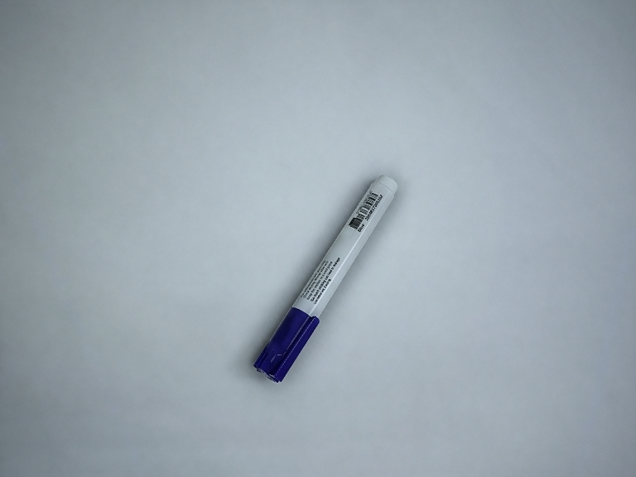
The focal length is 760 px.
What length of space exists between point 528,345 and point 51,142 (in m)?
0.291

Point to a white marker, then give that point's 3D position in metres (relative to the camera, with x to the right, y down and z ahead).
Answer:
(321,280), at (0.002, 0.022, 0.405)

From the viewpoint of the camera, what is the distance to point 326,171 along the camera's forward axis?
0.436m

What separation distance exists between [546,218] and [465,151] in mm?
65

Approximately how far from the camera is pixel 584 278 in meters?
0.466

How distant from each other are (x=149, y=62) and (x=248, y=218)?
0.103 metres

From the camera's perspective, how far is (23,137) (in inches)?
15.61

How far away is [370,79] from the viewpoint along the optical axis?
456 millimetres

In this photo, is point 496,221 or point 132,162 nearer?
point 132,162

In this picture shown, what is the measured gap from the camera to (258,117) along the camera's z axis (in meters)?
0.433

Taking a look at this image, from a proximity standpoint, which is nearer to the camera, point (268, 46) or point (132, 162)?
point (132, 162)

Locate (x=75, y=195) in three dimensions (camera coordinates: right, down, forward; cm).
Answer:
(-12.6, -2.3, 39.7)

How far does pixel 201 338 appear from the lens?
0.399m

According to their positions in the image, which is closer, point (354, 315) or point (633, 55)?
point (354, 315)

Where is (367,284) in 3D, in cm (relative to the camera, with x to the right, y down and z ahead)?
(2.8, 2.6, 42.9)

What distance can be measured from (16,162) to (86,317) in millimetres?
88

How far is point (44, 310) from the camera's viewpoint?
0.381 meters

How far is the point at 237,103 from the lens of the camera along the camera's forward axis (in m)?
0.431
